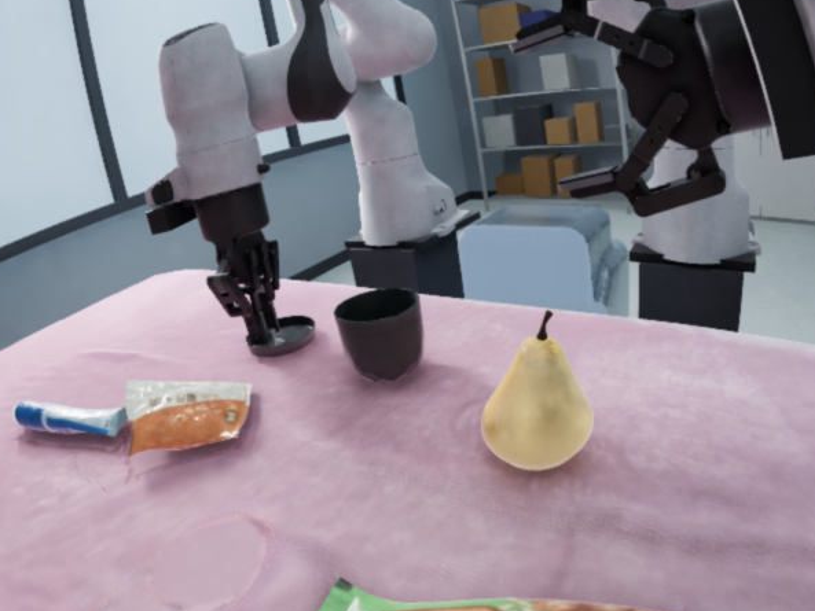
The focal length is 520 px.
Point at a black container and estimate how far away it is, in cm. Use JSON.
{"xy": [374, 338], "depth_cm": 42.5}
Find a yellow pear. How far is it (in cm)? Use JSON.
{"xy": [558, 415], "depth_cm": 29.1}
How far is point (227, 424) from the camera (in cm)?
41.6
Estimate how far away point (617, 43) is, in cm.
23.4
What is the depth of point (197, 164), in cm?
46.8
